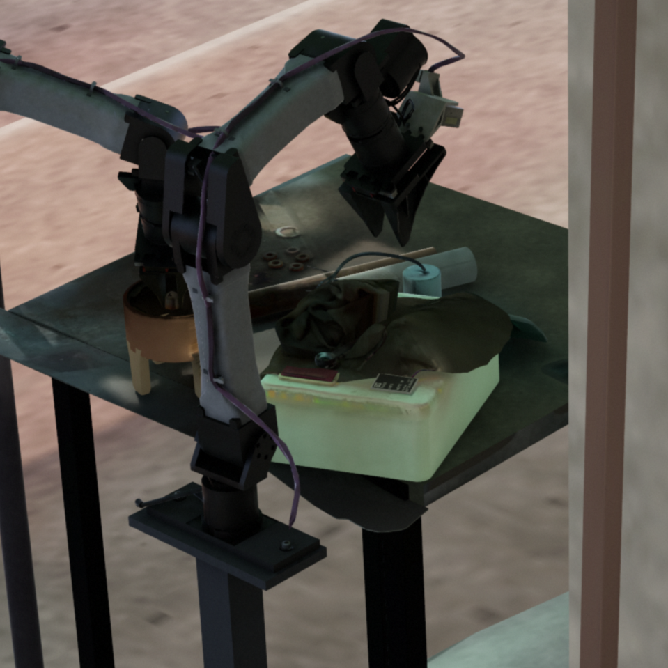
Q1. Camera distance of the surface at (x=464, y=353)? Answer in m.
A1. Estimated at 3.77 meters.

Q2. What distance separates the surface at (x=446, y=413) from the surface at (x=222, y=299)? Answer in m.
A2. It's about 0.41 meters.

Q3. Tell me the distance from the viewpoint to the surface at (x=407, y=207). Answer in m.
A3. 3.66 meters.

Q4. From this vantage point, how far off is the surface at (x=212, y=385)? Answer in m.
A4. 3.53 meters or so.

